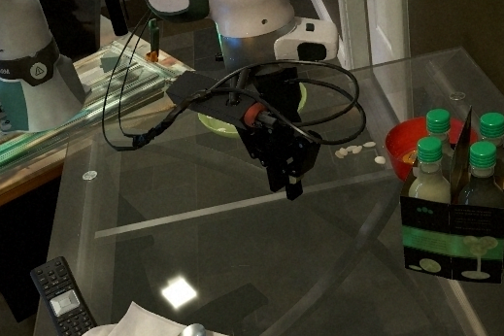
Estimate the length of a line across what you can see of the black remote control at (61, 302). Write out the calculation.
True size ~ 4.6 cm
Edge pixels: (47, 309), (81, 293)
Apparent size = sqrt((81 - 47)**2 + (309 - 293)**2) = 38 px
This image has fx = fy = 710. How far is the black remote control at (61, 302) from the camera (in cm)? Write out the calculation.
Distance = focal length * true size / apparent size = 710 * 4.6 / 38 = 85.9 cm
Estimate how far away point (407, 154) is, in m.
1.00
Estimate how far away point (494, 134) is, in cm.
77.0
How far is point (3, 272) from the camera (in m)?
1.96
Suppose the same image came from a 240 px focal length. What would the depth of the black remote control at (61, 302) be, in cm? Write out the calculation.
Distance = focal length * true size / apparent size = 240 * 4.6 / 38 = 29.1 cm
